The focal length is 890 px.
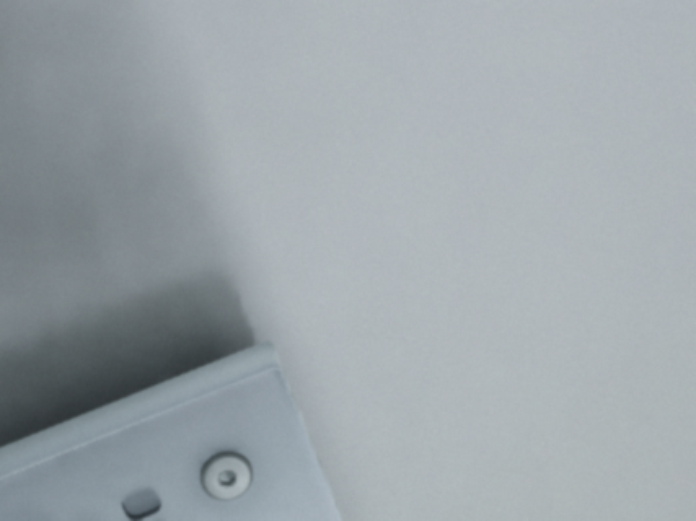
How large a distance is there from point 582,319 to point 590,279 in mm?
11

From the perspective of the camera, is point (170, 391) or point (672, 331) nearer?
point (170, 391)

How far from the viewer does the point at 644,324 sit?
0.793ft

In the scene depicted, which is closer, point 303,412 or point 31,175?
point 31,175

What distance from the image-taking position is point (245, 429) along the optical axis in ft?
0.592

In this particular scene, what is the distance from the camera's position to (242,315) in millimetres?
216

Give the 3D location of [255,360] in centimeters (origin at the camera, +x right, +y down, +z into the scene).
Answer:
(-1.9, 2.1, 18.3)

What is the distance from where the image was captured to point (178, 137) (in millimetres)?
201

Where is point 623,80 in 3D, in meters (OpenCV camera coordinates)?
(0.068, -0.045, 0.222)

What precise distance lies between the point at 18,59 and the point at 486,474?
159 mm

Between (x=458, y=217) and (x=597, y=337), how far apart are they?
0.054 meters

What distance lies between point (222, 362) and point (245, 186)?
44 millimetres

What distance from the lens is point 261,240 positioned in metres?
0.212

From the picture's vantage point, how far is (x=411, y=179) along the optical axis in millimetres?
216

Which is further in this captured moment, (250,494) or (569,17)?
(569,17)

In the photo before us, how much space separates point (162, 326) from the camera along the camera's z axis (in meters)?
0.212

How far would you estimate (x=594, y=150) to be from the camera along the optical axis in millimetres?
225
